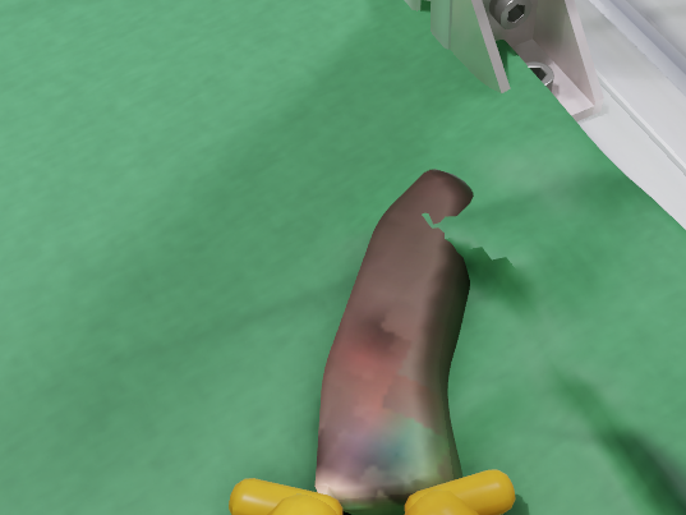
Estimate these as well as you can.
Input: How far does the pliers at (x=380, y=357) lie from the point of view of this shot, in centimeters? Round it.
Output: 19 centimeters.
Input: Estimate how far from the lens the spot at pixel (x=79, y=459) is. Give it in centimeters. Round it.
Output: 19 centimeters.
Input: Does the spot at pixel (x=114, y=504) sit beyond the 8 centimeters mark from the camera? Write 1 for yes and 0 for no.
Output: 1
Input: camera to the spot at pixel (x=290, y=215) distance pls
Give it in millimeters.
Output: 229 millimeters.
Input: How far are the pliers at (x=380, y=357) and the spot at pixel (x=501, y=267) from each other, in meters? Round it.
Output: 0.03 meters.
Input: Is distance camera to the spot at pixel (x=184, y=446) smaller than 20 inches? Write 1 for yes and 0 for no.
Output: 1
